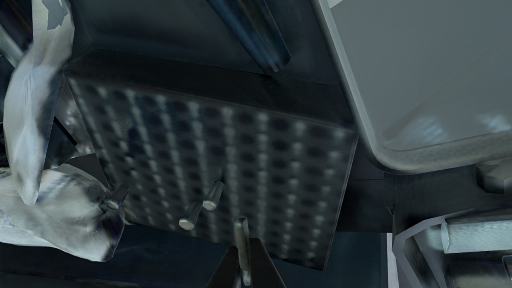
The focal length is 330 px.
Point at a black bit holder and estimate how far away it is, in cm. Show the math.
Location: (163, 128)
Opposite edges: (80, 115), (347, 182)
Span in the image = sqrt((347 - 80)^2 + (182 - 115)^2) = 275 px
Real span: about 9.8 cm
Distance from the camera = focal length * real span / span in the image = 330 * 9.8 / 275 = 11.8 cm
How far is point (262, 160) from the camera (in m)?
0.110
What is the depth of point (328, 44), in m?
0.072
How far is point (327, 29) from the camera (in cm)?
7.1
